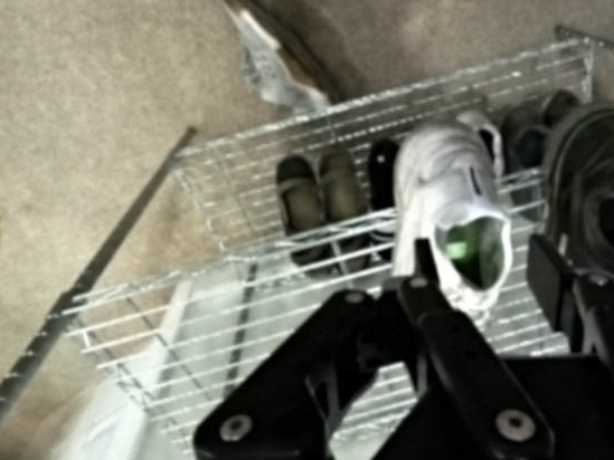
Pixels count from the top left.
(1) What distance separates the brown sandal seen at (x=337, y=187) from the camera? Use centimetres. A rough figure will do. Leave out the unit.
Solution: 90
(2) distance from camera to the grey sneaker seen at (x=266, y=58)? Use centimetres. A rough figure will do. Leave out the unit.
Solution: 83
(3) depth from camera for the spot at (x=321, y=351)
Use centimetres. A rough figure will do. Leave out the unit.
Solution: 10
(4) Is the distance from the camera to the spot at (x=140, y=104) greater than the distance to the spot at (x=298, y=160)?
Solution: Yep.
(5) whether the spot at (x=530, y=92) is farther from the viewer than the spot at (x=394, y=459)
Solution: Yep.
(6) Depth of the spot at (x=452, y=57) from the viewer? Use centimetres. A rough figure will do. Leave out the unit.
Solution: 89
(7) Give the depth of the spot at (x=191, y=415) relative to the camera. Use centimetres. A rough figure will do. Leave out the unit.
Solution: 90
